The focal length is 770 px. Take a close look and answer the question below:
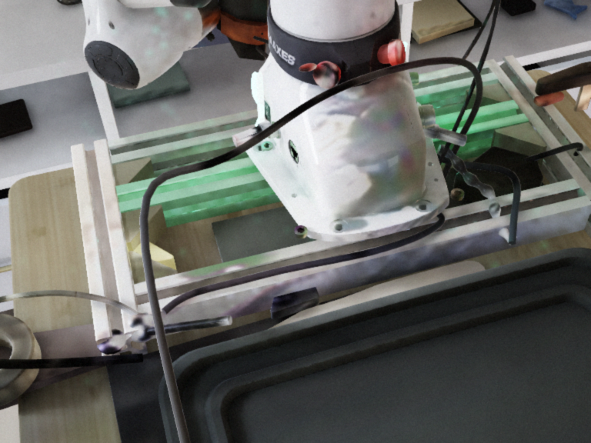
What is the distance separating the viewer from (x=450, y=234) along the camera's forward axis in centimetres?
71.2

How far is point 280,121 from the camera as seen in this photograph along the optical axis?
595 millimetres

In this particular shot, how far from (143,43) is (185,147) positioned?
0.134 m

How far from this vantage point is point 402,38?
1346 millimetres

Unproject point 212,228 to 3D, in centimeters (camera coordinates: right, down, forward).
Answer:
(-8.4, 0.7, 77.7)

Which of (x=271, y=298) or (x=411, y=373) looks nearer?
(x=411, y=373)

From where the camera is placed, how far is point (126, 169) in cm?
78.7

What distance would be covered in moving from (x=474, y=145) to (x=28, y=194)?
481 mm

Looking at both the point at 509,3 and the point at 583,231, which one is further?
the point at 509,3

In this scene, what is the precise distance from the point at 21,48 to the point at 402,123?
0.769m

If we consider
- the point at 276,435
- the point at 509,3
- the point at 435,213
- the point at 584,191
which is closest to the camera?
the point at 276,435

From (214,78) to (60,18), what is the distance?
313mm

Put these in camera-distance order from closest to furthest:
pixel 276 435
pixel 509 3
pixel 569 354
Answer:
1. pixel 276 435
2. pixel 569 354
3. pixel 509 3

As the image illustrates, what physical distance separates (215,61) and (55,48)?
373 mm

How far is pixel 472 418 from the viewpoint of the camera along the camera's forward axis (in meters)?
0.611

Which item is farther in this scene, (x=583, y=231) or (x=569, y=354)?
(x=583, y=231)

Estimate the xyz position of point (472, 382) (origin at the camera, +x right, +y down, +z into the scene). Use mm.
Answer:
(146, 133, 632)

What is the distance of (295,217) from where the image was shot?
0.696m

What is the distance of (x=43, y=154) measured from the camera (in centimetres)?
132.9

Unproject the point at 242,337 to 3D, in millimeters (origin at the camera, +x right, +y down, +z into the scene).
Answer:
(-45, 99, 657)

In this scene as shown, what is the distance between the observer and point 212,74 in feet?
4.809

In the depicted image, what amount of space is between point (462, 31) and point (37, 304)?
3.584 ft

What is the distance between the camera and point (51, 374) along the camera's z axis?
0.656 metres
